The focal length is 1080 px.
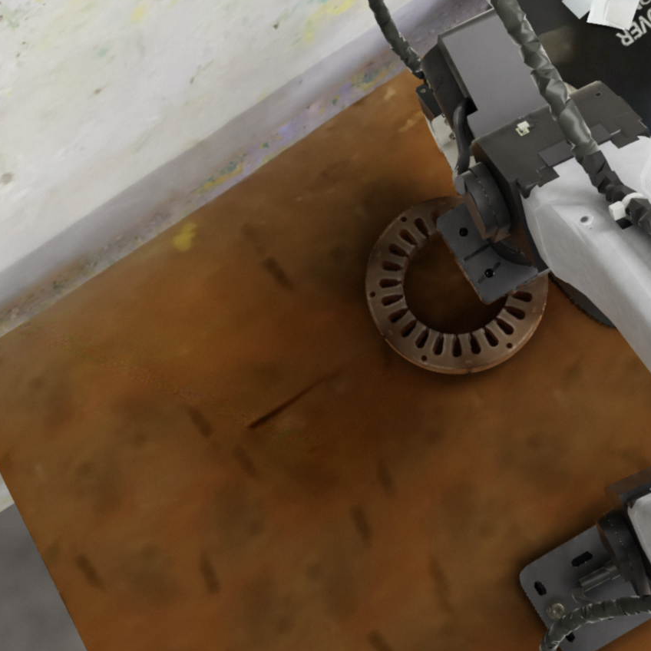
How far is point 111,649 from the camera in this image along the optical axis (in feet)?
2.601

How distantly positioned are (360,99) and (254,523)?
1.105 feet

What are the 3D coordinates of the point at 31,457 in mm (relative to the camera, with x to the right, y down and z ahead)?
(-226, 102, 830)

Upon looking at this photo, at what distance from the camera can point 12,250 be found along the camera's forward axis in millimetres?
900

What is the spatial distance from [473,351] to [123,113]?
31.7 cm

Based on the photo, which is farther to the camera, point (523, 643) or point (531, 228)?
point (523, 643)

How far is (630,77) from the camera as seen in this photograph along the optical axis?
81.7 cm

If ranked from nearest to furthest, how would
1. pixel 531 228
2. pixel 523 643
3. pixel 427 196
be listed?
pixel 531 228
pixel 523 643
pixel 427 196

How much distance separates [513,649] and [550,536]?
0.269 ft

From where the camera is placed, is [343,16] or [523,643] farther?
[343,16]

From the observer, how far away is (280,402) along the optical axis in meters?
0.811

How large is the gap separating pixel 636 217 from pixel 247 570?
457mm

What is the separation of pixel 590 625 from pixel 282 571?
0.217 metres

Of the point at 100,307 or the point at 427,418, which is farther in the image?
the point at 100,307

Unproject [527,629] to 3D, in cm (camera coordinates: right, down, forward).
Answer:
(14.0, 21.1, 75.5)

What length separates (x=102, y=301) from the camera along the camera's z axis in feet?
2.778

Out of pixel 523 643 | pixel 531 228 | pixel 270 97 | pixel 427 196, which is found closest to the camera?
pixel 531 228

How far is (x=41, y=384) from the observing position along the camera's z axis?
33.09 inches

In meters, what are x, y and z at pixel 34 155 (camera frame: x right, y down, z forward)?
(-0.214, -0.125, 0.792)

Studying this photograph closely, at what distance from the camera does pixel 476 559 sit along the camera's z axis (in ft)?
2.522

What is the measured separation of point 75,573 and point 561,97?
1.758 feet

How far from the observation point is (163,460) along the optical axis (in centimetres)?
81.5

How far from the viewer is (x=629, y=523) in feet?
2.056
